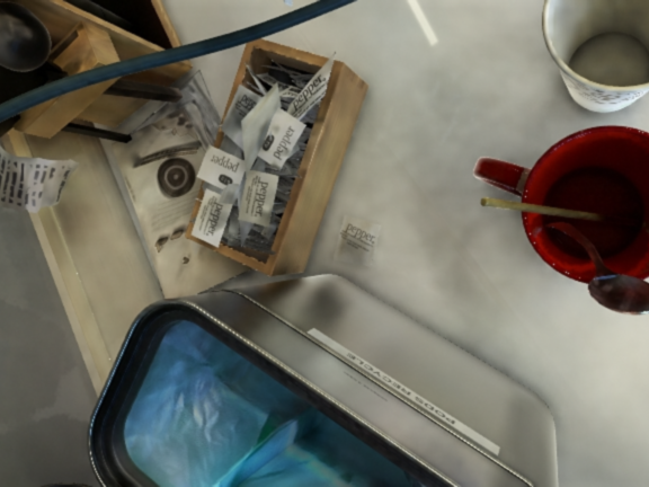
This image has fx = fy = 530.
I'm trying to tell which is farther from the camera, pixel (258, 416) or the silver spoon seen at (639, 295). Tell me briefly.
I'd go with pixel (258, 416).
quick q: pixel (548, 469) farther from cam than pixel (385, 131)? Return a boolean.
false
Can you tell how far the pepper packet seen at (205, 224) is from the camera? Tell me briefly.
Somewhere near 0.430 m.
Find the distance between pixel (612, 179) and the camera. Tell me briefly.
I'd say 0.377 m.
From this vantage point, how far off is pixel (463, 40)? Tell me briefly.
The camera is 0.426 m from pixel (463, 40).
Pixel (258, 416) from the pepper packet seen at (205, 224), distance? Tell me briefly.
Straight line: 0.157 m.
